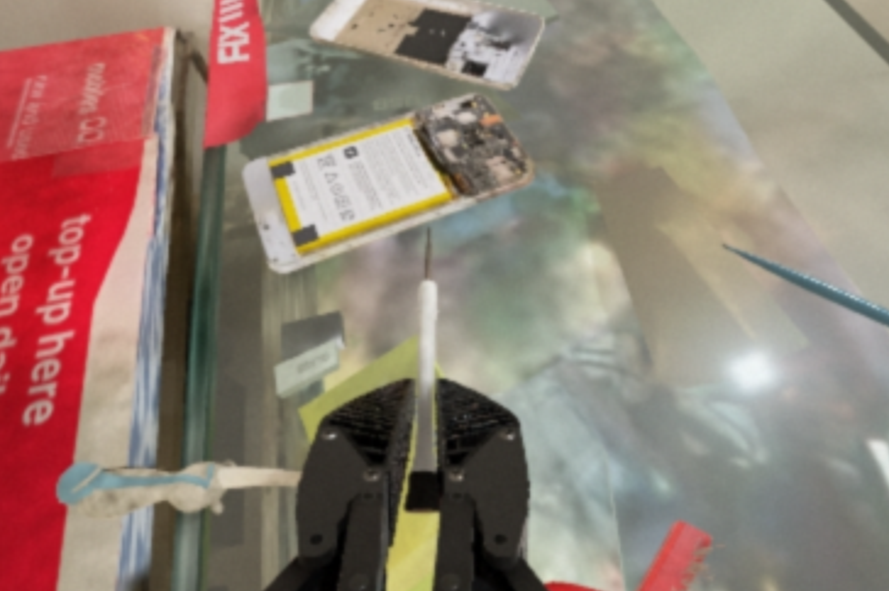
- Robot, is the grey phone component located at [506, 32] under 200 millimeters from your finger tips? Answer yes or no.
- No
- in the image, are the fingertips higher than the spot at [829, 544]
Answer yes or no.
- Yes.
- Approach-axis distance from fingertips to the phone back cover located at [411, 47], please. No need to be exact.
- The phone back cover located at [411, 47] is 0.18 meters ahead.
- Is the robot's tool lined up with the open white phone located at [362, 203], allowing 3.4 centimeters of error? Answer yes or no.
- No
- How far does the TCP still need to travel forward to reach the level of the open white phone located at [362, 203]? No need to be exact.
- Looks like 0.08 meters.
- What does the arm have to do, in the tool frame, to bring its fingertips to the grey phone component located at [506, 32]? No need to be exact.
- The fingertips will meet the grey phone component located at [506, 32] after a gripper-frame move of 0.05 meters right, 0.17 meters up and 0.18 meters forward.
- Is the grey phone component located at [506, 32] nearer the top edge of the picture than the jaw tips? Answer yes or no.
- Yes.
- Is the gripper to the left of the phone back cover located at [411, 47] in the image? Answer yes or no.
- No
